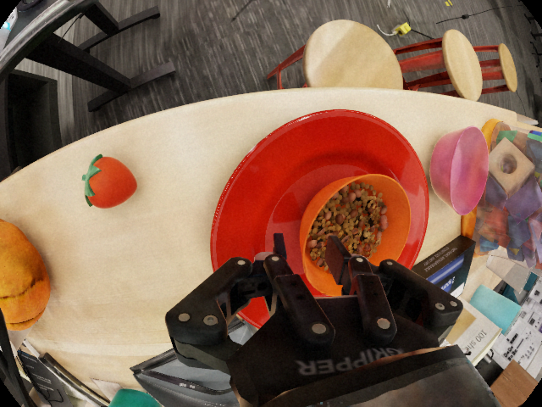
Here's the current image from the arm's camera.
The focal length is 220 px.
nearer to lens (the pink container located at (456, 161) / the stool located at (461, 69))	the pink container
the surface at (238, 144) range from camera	18.8cm
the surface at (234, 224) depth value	18.4cm
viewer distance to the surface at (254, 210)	18.9cm
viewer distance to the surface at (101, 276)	19.0cm
